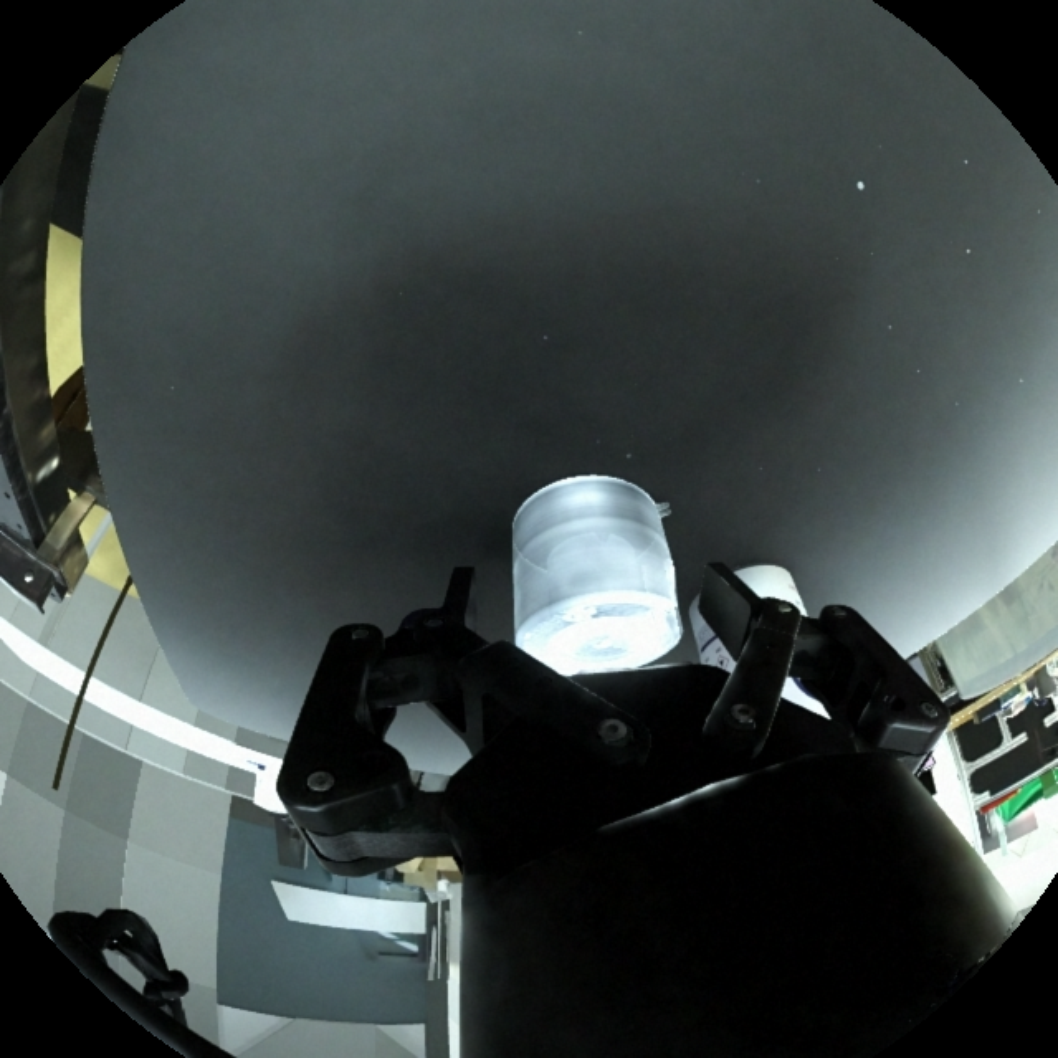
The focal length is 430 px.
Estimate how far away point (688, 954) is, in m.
0.020
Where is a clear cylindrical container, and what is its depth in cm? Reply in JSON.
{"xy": [579, 604], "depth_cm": 12.1}
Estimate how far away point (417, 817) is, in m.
0.062
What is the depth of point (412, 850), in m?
0.060
